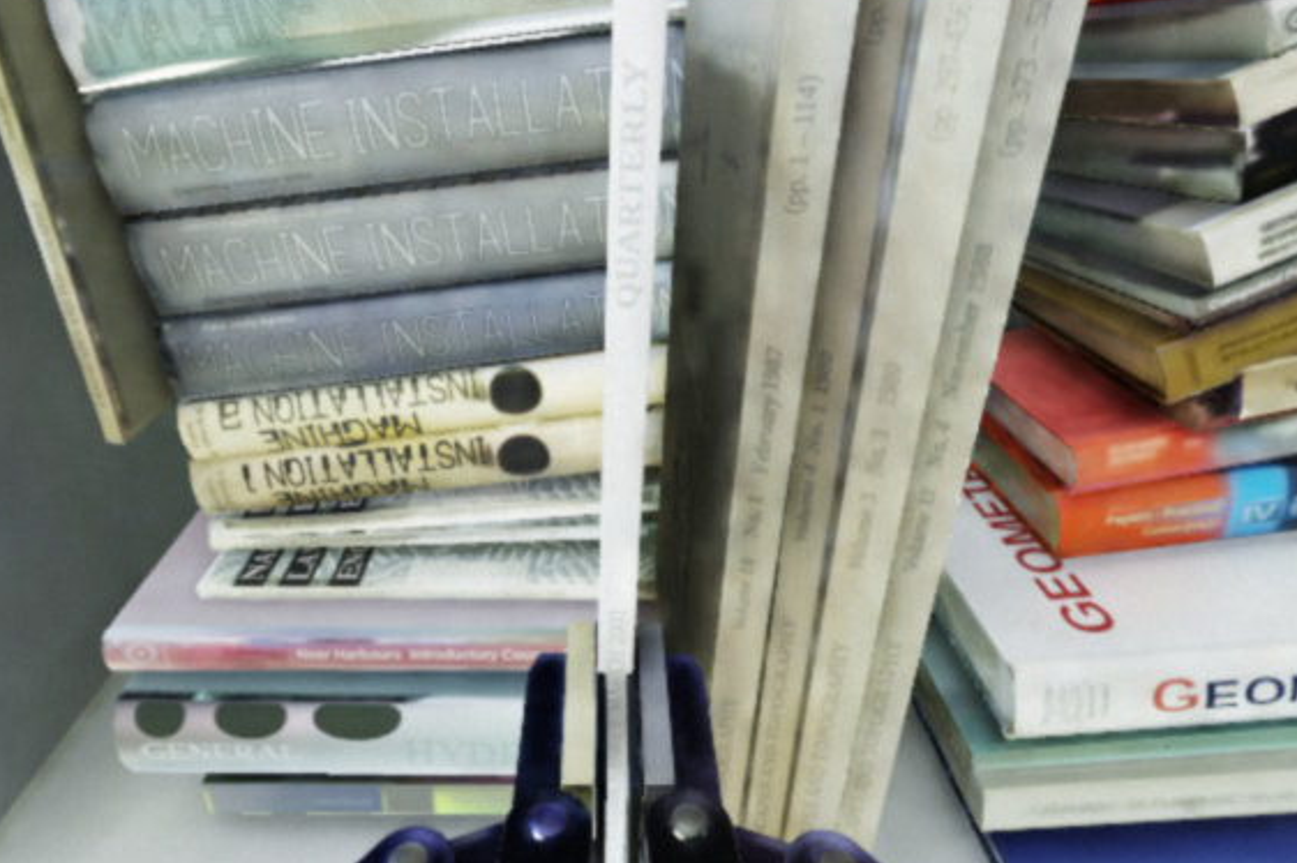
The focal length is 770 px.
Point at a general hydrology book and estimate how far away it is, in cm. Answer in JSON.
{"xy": [165, 716], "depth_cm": 31.9}
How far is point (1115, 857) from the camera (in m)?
0.348
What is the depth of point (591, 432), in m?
0.340
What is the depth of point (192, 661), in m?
0.328
